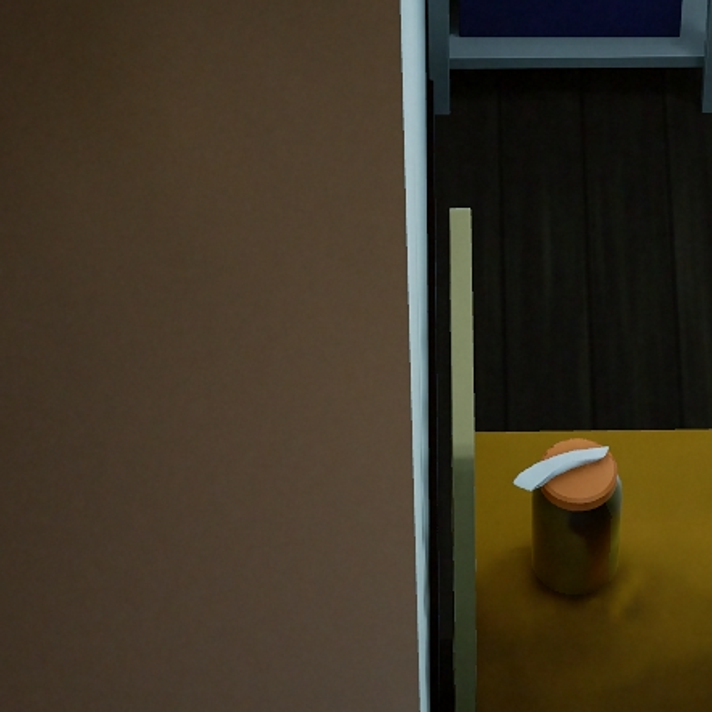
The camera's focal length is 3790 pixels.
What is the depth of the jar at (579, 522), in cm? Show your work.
True span: about 10.5 cm
Edges: (531, 522), (620, 522)
Apparent span = 620 - 531 = 89 px
Depth = focal length * true span / apparent span = 3790 * 10.5 / 89 = 447.1 cm
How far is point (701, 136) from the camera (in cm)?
555.3
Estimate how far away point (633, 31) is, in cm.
549.9
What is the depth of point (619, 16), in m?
5.47
